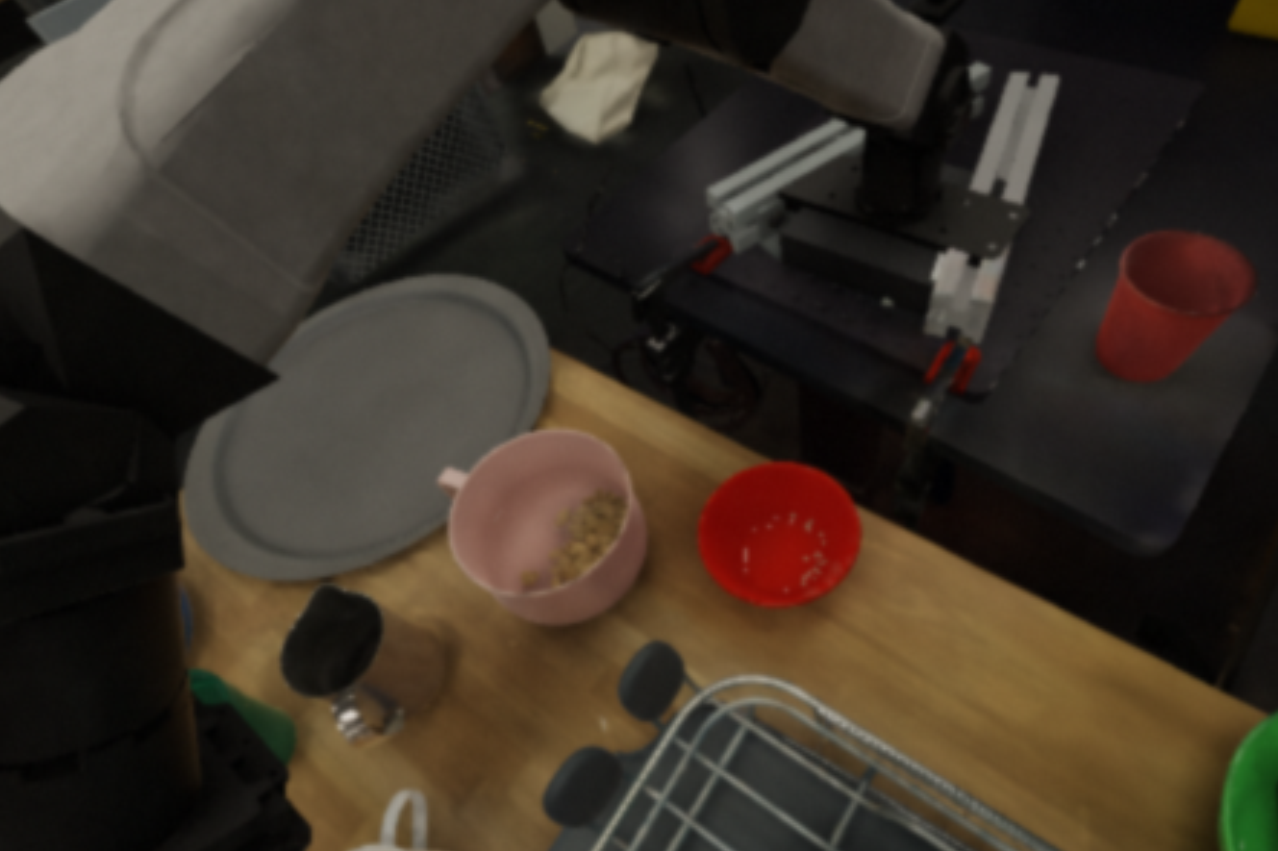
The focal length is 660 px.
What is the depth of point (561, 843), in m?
0.40
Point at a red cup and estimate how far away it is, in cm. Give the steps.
Pixel: (1155, 278)
Opposite edges: (1122, 254), (1202, 341)
Apparent size = sqrt((1202 - 1122)^2 + (341 - 254)^2) = 118 px
Physical size: about 7.8 cm
Depth = focal length * physical size / apparent size = 660 * 7.8 / 118 = 43.6 cm
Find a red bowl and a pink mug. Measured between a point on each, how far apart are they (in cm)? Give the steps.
Red bowl: pixel (786, 506), depth: about 49.8 cm
Pink mug: pixel (543, 477), depth: about 51.9 cm
Gap in the image plane: about 19.0 cm
Depth gap = 51.9 - 49.8 = 2.1 cm
Straight-line distance = sqrt(gap in the image plane^2 + depth gap^2) = sqrt(19.0^2 + 2.1^2) = 19.1 cm
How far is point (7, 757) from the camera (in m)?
0.17
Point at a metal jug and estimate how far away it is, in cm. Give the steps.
Pixel: (382, 673)
Opposite edges: (291, 626), (423, 707)
Apparent size = sqrt((423 - 291)^2 + (707 - 626)^2) = 155 px
Physical size: about 10.2 cm
Depth = focal length * physical size / apparent size = 660 * 10.2 / 155 = 43.4 cm
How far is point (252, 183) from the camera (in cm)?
15.0
